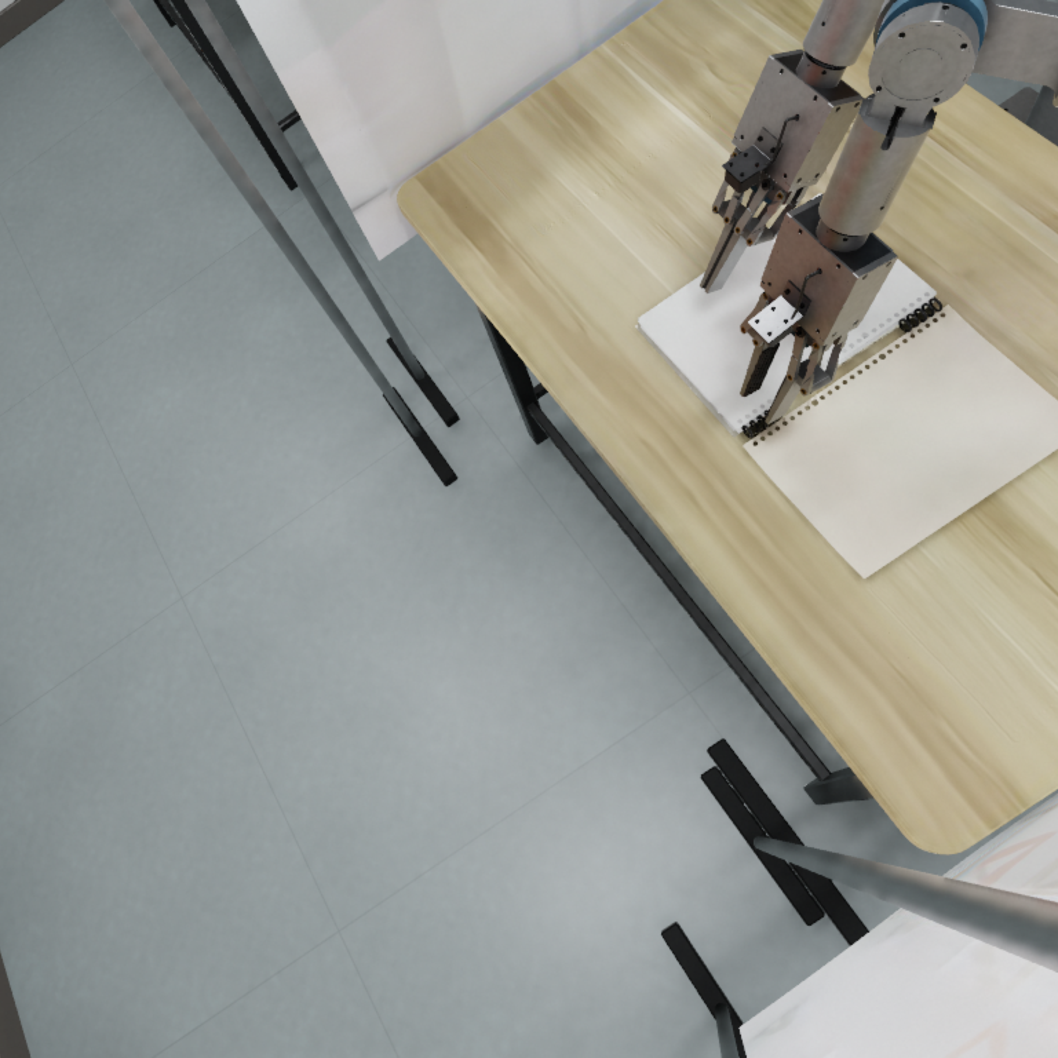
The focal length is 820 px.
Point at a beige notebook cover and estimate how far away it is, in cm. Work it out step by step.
Pixel: (942, 456)
Endpoints: (796, 507), (1011, 362)
Size in pixels = √((1011 - 796)² + (507 - 362)²) = 259 px
Real size ≈ 26.1 cm
Distance = focal length · real size / size in pixels = 820 · 26.1 / 259 = 82.6 cm
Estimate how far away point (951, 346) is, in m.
0.857
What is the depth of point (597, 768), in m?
1.525
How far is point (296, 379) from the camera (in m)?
2.000
